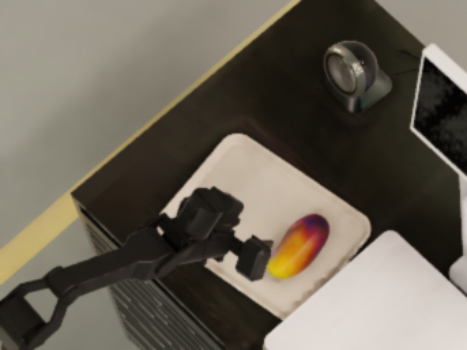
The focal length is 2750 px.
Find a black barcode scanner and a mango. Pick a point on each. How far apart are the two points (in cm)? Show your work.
Black barcode scanner: at (350, 79), depth ≈ 465.9 cm
Mango: at (300, 237), depth ≈ 459.0 cm
Difference in the image plane ≈ 28.2 cm
Depth difference = 465.9 − 459.0 = 6.9 cm
Total distance = √(difference in the image plane² + depth difference²) = √(28.2² + 6.9²) = 29.0 cm
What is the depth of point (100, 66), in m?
5.699
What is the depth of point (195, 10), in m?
5.750
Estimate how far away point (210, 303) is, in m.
4.611
